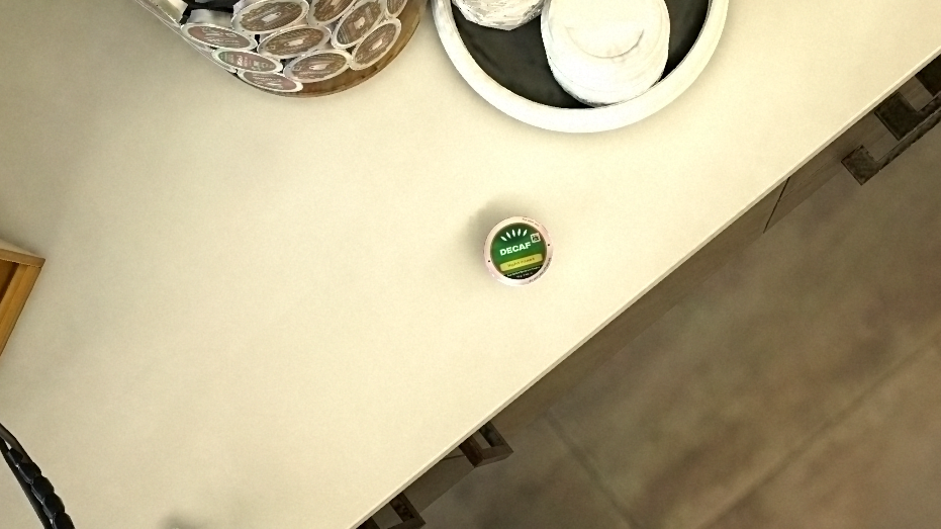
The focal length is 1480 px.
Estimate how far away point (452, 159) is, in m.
1.137
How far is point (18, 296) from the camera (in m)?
1.133
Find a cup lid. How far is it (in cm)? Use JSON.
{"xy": [594, 29], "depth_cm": 105.3}
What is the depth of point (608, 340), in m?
1.591
